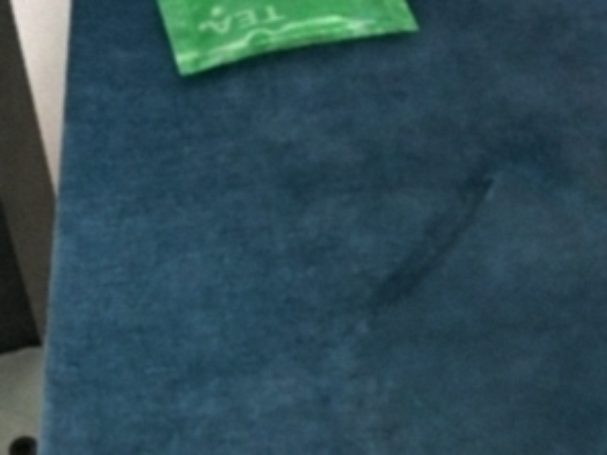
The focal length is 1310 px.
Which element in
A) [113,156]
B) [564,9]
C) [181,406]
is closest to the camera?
[181,406]

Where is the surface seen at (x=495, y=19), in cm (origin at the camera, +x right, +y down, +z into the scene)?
(8.0, -8.7, 54.3)

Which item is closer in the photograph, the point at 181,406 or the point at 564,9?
the point at 181,406

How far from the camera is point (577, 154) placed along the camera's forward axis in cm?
50.0

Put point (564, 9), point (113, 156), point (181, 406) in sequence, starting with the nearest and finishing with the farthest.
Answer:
1. point (181, 406)
2. point (113, 156)
3. point (564, 9)

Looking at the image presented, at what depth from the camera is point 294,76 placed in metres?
0.522

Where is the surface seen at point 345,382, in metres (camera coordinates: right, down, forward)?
(0.014, 0.052, 0.441)

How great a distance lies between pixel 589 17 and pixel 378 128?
0.363 feet

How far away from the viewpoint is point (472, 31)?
0.539 m

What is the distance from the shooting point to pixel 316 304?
1.507 feet

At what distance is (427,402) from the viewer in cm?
43.7

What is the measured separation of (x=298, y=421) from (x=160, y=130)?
135 millimetres

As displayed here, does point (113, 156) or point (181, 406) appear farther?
point (113, 156)

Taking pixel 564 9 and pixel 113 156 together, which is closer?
pixel 113 156

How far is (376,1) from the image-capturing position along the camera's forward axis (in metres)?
0.540

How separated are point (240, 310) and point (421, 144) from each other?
101 mm

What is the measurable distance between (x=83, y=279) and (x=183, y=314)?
38 millimetres

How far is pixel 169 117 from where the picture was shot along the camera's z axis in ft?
1.670

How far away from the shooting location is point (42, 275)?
1147 mm

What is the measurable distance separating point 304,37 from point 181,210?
0.093 metres

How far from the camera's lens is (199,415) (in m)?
0.434

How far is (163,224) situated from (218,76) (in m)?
0.074

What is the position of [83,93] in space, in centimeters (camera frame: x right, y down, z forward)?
(-8.5, -5.2, 51.6)
